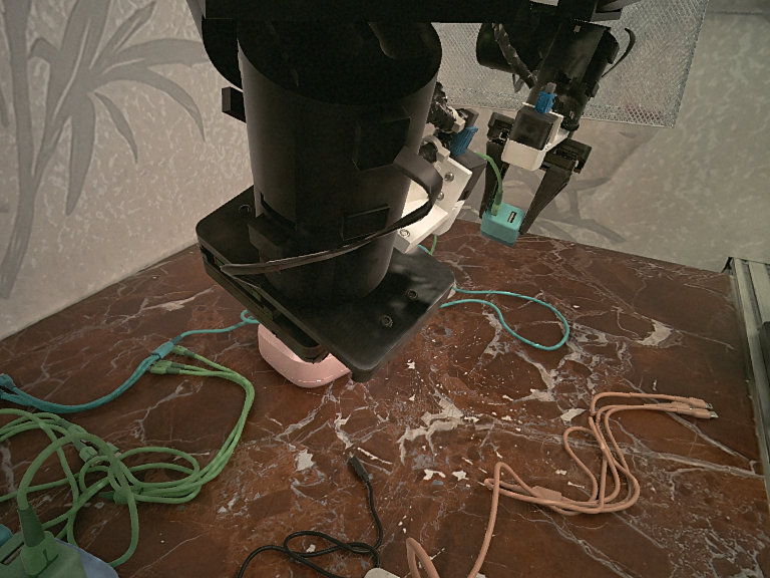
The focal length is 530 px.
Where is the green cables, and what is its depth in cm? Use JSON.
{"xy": [34, 417], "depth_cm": 38.1}
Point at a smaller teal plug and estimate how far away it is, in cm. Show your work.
Position in the image: (495, 224)
Endpoints: (486, 210), (520, 225)
Size in the image = √((520 − 486)² + (225 − 210)²) = 37 px
True size ≈ 3.8 cm
Distance from the camera = focal length × true size ÷ size in the image = 530 × 3.8 ÷ 37 = 54.4 cm
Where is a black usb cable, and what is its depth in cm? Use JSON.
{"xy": [370, 549], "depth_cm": 35.4}
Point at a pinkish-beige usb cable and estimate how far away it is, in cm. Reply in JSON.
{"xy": [579, 507], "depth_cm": 37.0}
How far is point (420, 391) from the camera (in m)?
0.503
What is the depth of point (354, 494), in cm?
39.9
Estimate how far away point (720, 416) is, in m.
0.486
